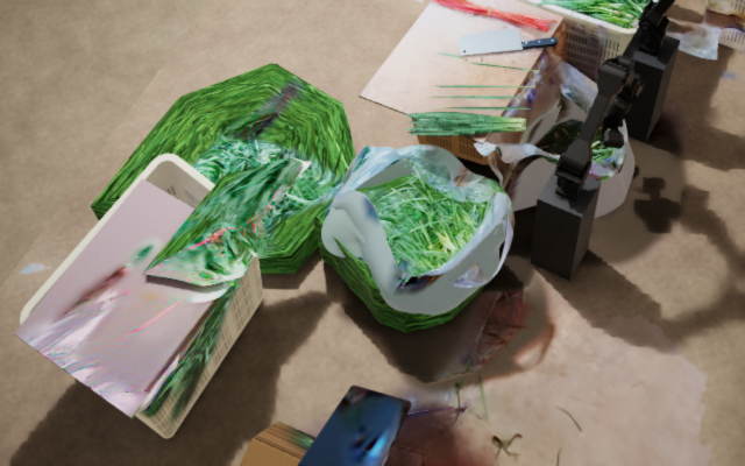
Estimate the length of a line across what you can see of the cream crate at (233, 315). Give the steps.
True size ≈ 58.0 cm
Opposite edges: (151, 428), (261, 281)
Apparent size = √((261 − 151)² + (428 − 281)²) = 184 px
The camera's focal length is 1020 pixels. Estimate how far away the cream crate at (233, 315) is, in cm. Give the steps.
Depth = focal length × true size ÷ apparent size = 1020 × 58.0 ÷ 184 = 321.5 cm
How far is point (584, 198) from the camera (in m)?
2.98
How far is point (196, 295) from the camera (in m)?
2.88
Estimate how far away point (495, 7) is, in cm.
340.3
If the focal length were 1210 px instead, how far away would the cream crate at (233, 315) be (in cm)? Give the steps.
Depth = focal length × true size ÷ apparent size = 1210 × 58.0 ÷ 184 = 381.4 cm
